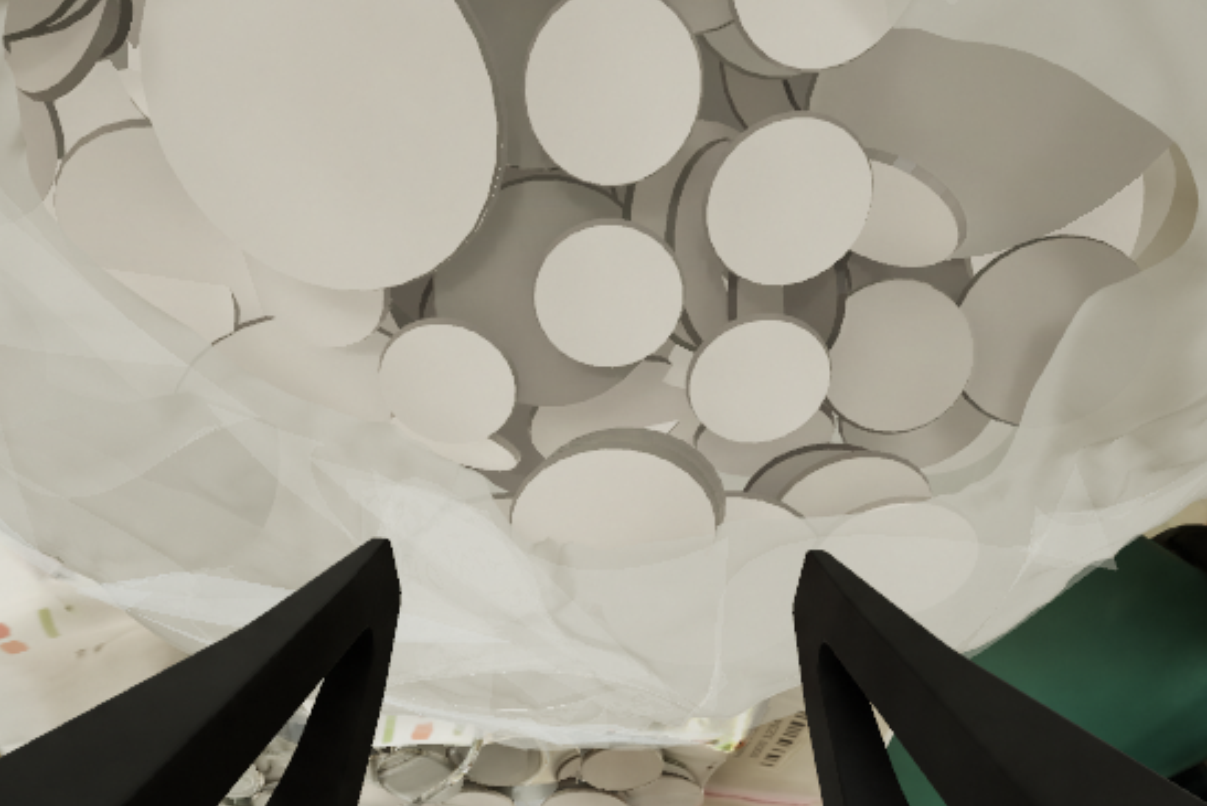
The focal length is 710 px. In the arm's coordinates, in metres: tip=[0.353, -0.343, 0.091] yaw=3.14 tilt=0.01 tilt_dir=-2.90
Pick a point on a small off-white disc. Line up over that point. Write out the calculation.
Small off-white disc: pixel (762, 199)
Spot straight below the gripper: (598, 443)
Gap right in the image ≈ 0.028 m
Gap up in the image ≈ 0.048 m
Image right, in the arm's axes = (cos(yaw), sin(yaw)) = (cos(3.14), sin(3.14)) = (-1.000, 0.002)
Image up, in the arm's axes = (-sin(yaw), cos(yaw)) = (-0.002, -1.000)
Move = gap right * image right + gap up * image up = 0.028 * (-1.000, 0.002) + 0.048 * (-0.002, -1.000) = (-0.028, -0.048) m
New position = tip + move = (0.353, -0.343) + (-0.028, -0.048) = (0.325, -0.391) m
Distance to move = sqrt((-0.028)^2 + (-0.048)^2) = 0.056 m
Already lined up (within 0.02 m)? 0.056 >= 0.02, so no
